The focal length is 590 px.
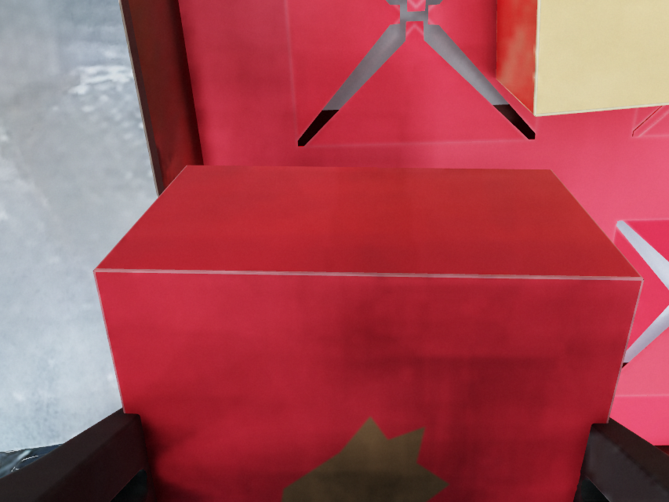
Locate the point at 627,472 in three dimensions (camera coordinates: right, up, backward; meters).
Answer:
(0.042, -0.032, -0.084)

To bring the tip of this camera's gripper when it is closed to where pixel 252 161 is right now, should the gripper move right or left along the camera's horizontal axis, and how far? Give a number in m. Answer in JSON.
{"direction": "left", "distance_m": 0.034}

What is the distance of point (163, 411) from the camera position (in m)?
0.099

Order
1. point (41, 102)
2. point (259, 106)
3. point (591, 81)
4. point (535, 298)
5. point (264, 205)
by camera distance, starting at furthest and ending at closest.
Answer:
point (41, 102)
point (259, 106)
point (591, 81)
point (264, 205)
point (535, 298)

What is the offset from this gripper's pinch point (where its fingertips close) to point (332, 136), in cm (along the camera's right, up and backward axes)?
(-0.6, 7.2, -8.9)

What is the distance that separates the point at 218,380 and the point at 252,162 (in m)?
0.125

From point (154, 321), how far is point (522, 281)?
0.181 ft

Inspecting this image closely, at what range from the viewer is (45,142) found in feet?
0.934

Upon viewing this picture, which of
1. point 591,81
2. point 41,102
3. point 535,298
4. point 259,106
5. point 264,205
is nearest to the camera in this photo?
point 535,298

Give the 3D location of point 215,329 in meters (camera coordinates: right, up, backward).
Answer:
(-0.018, -0.012, -0.091)

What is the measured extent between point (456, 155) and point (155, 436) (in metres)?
0.140

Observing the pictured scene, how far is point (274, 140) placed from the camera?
20.4 cm

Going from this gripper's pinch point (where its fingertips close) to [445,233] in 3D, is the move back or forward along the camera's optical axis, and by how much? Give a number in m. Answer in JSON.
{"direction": "back", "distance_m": 0.017}

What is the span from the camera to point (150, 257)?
0.091 meters

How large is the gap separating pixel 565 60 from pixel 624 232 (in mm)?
114

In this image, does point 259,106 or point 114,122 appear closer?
point 259,106

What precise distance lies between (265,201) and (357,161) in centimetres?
9.9

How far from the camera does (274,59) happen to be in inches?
7.57

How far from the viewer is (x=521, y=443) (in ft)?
0.321

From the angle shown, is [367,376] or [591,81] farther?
[591,81]

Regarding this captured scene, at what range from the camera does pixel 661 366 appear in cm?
24.3

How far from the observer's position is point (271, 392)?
0.313ft

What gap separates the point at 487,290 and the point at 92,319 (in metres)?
0.236

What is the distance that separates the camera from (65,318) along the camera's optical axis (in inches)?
10.78

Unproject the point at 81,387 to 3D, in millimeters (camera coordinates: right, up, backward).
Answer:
(-117, -63, -279)

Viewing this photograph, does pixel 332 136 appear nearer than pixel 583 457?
No

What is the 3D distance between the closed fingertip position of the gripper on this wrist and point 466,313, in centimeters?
3.9
